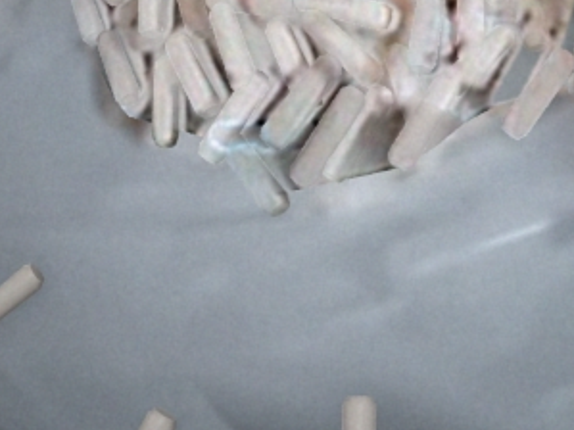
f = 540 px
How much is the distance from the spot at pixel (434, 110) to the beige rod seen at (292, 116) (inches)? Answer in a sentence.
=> They're about 1.6 in apart.
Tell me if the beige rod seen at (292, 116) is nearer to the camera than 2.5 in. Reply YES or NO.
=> NO
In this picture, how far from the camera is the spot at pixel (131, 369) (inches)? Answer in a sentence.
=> It's 6.1 in away.
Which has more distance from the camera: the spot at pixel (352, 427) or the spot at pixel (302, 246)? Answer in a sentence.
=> I'd go with the spot at pixel (302, 246).
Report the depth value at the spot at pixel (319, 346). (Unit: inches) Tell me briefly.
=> Looks like 5.9 in.
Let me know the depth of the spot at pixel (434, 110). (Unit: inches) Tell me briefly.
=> 6.0 in from the camera.
